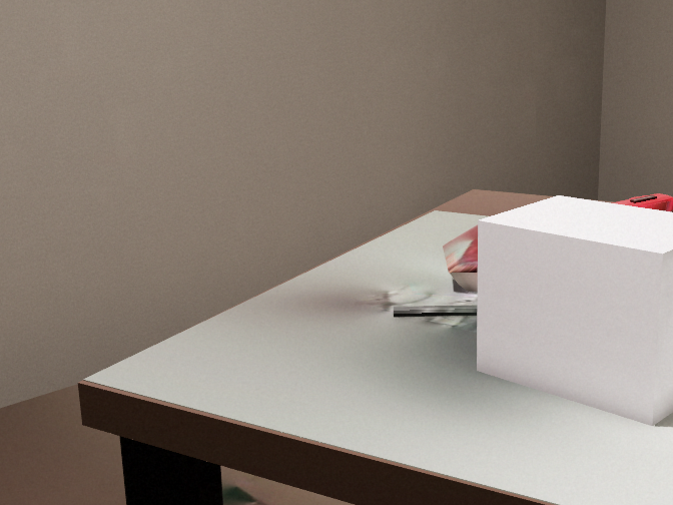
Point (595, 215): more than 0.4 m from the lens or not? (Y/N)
Y.
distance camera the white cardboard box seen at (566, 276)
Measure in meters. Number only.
0.549
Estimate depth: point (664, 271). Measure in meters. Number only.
0.507
